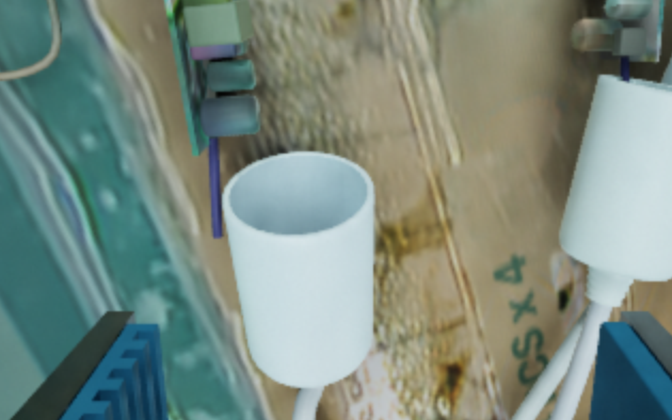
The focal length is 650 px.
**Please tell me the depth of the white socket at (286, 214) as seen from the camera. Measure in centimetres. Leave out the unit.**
13.8

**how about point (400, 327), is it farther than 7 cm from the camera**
yes

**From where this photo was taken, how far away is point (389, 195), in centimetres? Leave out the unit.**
15.5

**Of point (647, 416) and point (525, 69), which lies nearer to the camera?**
point (647, 416)

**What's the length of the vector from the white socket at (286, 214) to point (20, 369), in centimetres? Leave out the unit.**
6.5

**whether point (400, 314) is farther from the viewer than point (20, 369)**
yes

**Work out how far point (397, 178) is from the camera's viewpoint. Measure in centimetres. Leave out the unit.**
15.4

